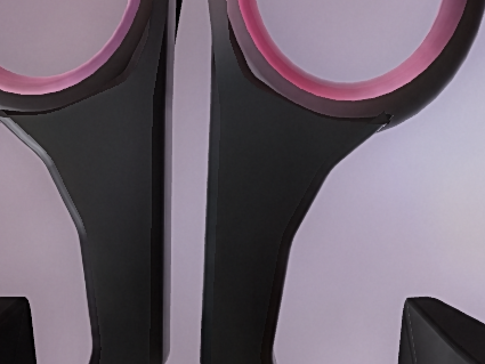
(1) What's the offset between my fingertips and the surface at (274, 98), per axis of my own frame?
Solution: Right: 0.6 cm / up: 2.1 cm / forward: 1.3 cm.
(2) What's the offset between my fingertips and the surface at (158, 55), per axis of my own frame?
Solution: Left: 0.6 cm / up: 2.5 cm / forward: 1.5 cm.
